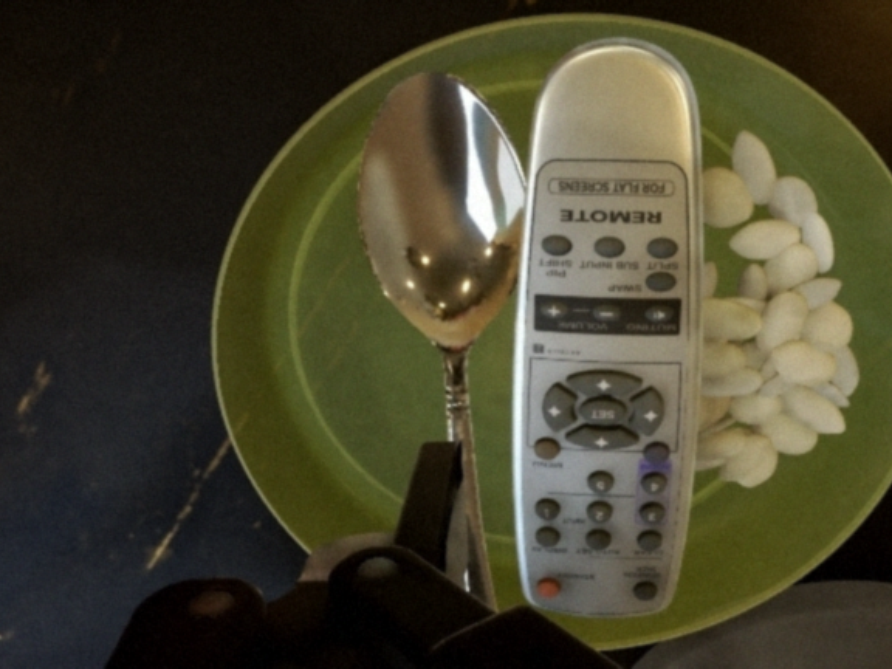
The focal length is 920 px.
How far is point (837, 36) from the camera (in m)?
0.221
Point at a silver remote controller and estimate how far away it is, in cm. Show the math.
Location: (596, 448)
Edges: (514, 323), (702, 331)
Apparent span = √((702 − 514)² + (331 − 323)²) = 188 px
Physical span ≈ 4.5 cm
Distance = focal length × physical span / apparent span = 920 × 4.5 / 188 = 22.0 cm
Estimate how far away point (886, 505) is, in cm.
28.6
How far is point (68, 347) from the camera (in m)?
0.255
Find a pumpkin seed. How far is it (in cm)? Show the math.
Location: (751, 152)
Edges: (736, 138), (774, 196)
Apparent span = √((774 − 736)² + (196 − 138)²) = 69 px
Physical span ≈ 1.8 cm
Distance = focal length × physical span / apparent span = 920 × 1.8 / 69 = 24.0 cm
